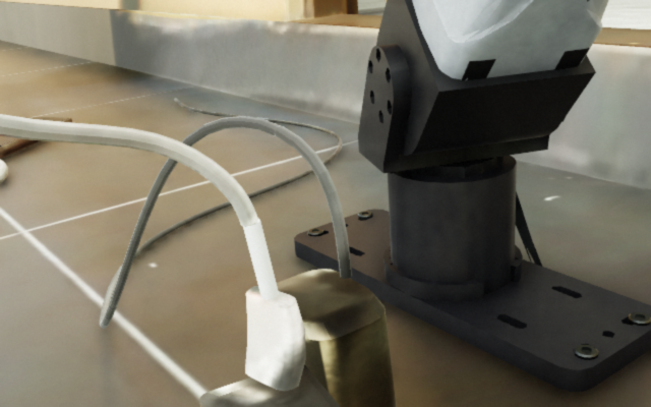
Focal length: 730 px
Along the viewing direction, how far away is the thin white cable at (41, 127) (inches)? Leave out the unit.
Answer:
5.5
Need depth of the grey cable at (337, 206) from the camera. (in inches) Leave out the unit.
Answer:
7.9
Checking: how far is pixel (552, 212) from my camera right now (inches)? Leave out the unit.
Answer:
18.6
